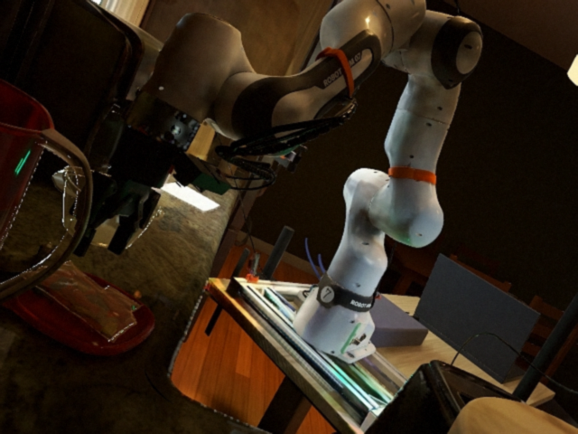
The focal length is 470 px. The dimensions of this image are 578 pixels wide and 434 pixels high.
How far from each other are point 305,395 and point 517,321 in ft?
2.604

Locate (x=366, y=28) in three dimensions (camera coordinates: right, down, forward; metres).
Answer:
(0.110, -0.268, 0.675)

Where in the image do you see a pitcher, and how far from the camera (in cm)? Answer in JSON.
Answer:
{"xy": [25, 143], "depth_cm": 35.9}

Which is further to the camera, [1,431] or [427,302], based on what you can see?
[427,302]

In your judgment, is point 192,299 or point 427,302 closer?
point 192,299

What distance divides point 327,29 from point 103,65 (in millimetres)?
458

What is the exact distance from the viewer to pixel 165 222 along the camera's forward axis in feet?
3.522

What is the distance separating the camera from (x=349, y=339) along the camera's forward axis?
3.285ft

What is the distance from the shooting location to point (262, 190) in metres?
2.570

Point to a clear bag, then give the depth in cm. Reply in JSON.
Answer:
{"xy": [80, 288], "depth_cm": 59.8}

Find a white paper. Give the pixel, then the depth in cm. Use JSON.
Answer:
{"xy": [184, 194], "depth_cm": 137.4}

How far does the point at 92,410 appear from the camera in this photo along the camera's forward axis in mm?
458

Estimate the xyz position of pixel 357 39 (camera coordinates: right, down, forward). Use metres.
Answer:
(0.094, -0.244, 0.652)

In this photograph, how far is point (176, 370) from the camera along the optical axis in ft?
7.145

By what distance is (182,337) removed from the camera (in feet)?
2.229

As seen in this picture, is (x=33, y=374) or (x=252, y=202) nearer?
(x=33, y=374)

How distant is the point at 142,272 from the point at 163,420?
0.337 metres

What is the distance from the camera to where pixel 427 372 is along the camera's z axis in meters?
0.437

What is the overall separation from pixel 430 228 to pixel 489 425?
0.801 m

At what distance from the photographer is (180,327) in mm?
687
